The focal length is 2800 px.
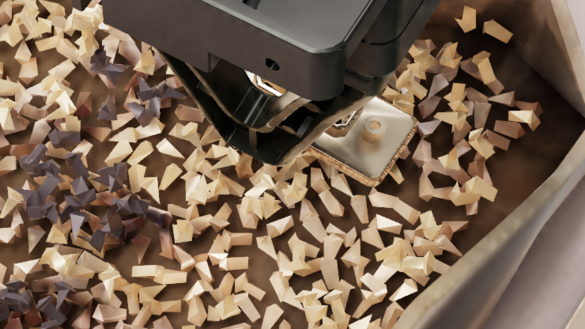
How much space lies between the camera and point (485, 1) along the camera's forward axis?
513 mm

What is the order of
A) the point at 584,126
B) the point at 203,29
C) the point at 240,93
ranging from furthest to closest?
the point at 584,126
the point at 240,93
the point at 203,29

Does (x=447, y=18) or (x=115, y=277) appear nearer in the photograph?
(x=115, y=277)

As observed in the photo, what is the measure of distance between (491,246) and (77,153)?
0.079m

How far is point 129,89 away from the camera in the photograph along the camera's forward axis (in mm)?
512

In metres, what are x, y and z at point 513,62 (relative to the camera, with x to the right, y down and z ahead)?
(0.041, -0.019, 0.523)

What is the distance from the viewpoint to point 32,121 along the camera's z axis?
511 millimetres

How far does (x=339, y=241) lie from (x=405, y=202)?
0.016m

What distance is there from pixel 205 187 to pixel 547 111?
0.221 feet

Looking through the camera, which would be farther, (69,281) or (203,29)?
(69,281)

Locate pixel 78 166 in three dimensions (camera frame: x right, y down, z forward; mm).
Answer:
(-38, 0, 499)

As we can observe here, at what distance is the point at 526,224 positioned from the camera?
47.5cm

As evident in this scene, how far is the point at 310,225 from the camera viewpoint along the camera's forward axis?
499mm

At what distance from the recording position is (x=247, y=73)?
0.503 m

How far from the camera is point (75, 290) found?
487 mm

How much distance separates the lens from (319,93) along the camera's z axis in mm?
397

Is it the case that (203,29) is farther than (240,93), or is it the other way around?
(240,93)

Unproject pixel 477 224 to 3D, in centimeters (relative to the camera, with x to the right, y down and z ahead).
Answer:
(3.3, 1.1, 50.5)

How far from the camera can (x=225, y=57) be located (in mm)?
401

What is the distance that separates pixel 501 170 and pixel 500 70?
0.021m

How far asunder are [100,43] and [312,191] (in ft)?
0.163

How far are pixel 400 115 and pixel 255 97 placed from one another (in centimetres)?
3.2

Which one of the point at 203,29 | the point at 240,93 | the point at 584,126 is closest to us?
the point at 203,29
